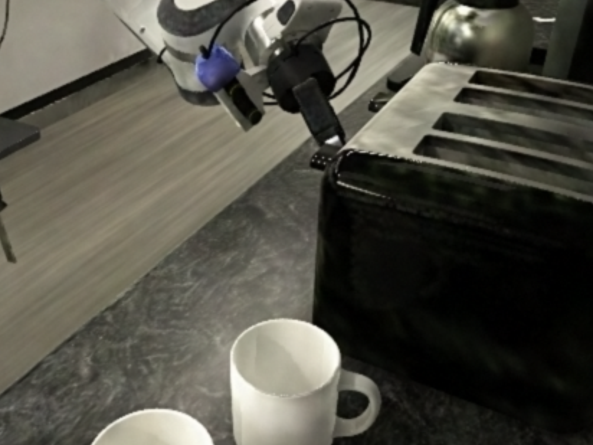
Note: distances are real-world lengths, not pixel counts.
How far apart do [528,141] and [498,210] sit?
0.12 meters

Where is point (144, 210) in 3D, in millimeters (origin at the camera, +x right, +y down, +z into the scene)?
(-561, -42, 2411)

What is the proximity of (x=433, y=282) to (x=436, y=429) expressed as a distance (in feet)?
0.39

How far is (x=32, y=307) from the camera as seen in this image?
1.94 meters

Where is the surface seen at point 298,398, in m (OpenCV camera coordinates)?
(0.001, 0.114, 0.428)

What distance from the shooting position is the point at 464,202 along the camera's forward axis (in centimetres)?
47.2

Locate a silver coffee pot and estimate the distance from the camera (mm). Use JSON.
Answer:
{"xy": [488, 20], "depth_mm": 1024}

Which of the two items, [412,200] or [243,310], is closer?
[412,200]

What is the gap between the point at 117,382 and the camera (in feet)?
1.81

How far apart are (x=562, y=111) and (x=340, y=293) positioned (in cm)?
25.6

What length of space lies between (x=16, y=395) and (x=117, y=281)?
5.114 ft

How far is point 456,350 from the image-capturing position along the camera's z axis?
526 mm

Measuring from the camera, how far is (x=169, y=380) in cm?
55.6

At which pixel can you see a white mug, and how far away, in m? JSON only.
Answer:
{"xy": [284, 412], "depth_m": 0.434}

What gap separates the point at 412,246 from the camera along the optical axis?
49.7cm

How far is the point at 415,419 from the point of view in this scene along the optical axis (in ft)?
1.75

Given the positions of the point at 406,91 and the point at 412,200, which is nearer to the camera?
the point at 412,200

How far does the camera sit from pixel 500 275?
0.47 m
